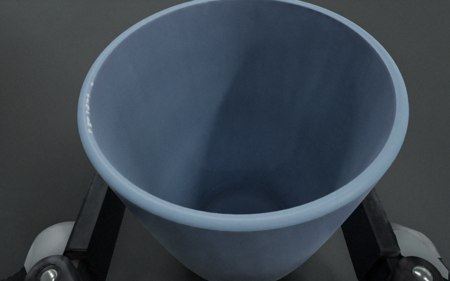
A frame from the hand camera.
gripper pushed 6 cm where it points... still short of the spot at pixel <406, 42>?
Yes.
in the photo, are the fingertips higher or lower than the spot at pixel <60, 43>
Lower.
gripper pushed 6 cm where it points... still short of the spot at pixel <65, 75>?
Yes.
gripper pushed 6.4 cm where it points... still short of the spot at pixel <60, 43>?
Yes.
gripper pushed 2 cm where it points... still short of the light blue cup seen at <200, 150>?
No.
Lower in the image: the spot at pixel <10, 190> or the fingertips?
The spot at pixel <10, 190>.
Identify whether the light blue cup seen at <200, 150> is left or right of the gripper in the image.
Left.
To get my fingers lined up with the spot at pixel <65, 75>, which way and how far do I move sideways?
Left: 13.0 cm.
